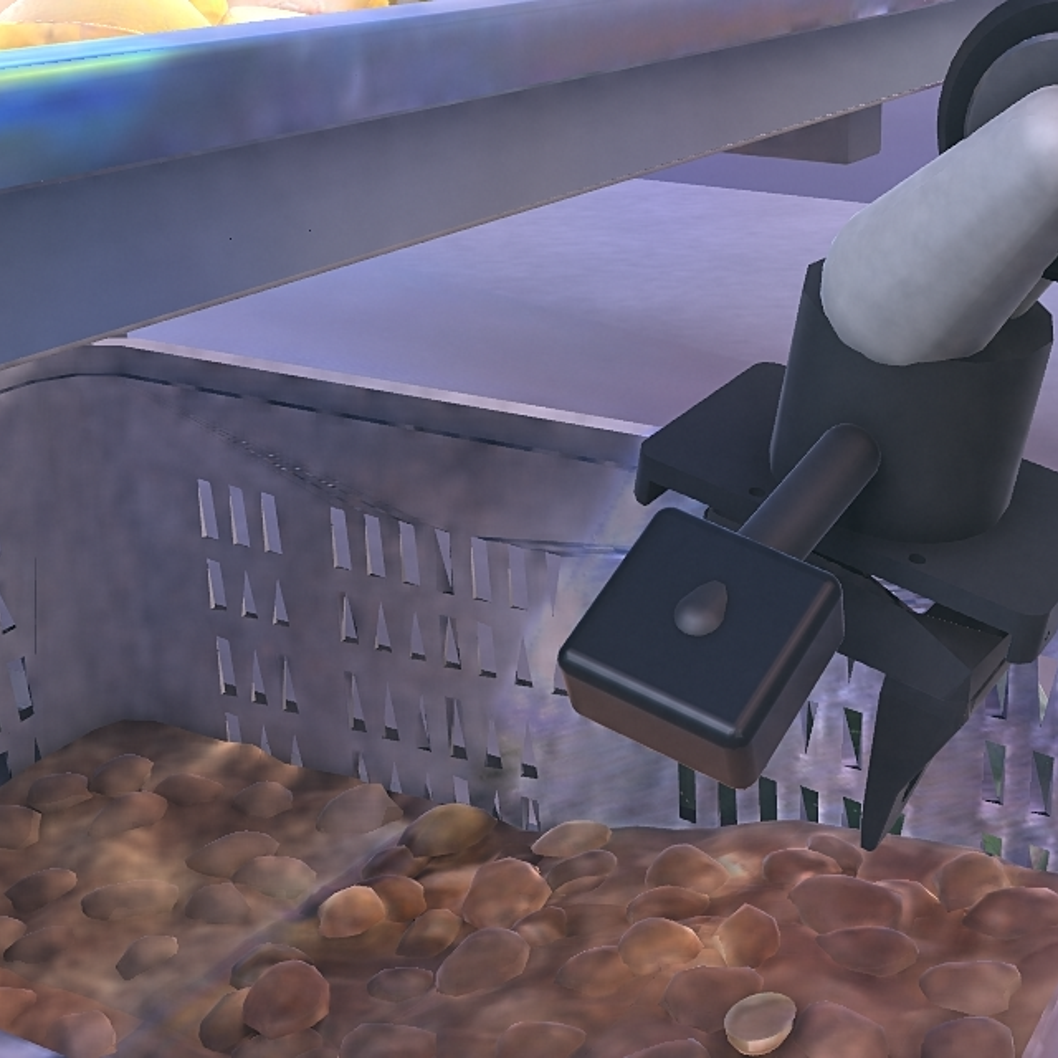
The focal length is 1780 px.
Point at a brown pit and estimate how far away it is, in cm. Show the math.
Pixel: (486, 966)
Endpoints: (436, 983), (523, 940)
Span in pixels = sqrt((523 - 436)^2 + (983 - 940)^2) = 97 px
True span ≈ 3.2 cm
Depth = focal length * true span / span in pixels = 1780 * 3.2 / 97 = 58.7 cm
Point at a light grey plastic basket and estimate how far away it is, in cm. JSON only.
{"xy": [114, 419], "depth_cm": 74.3}
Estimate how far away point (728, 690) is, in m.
0.326
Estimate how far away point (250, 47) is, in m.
0.308
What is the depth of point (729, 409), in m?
0.430
